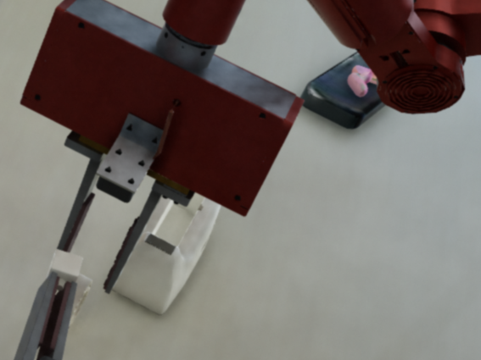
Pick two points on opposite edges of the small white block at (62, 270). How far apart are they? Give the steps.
True size ≈ 1.8 cm
Edges: (49, 266), (77, 276)
Size in the image = √((77 - 49)² + (276 - 266)²) = 30 px
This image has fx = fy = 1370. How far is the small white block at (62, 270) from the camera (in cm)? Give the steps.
Depth = focal length · true size / size in the image = 1370 · 1.8 / 30 = 82.2 cm
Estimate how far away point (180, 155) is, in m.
0.864
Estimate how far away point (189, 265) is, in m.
1.008
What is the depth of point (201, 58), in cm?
84.1
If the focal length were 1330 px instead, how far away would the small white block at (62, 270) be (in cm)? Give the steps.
Depth = focal length · true size / size in the image = 1330 · 1.8 / 30 = 79.8 cm
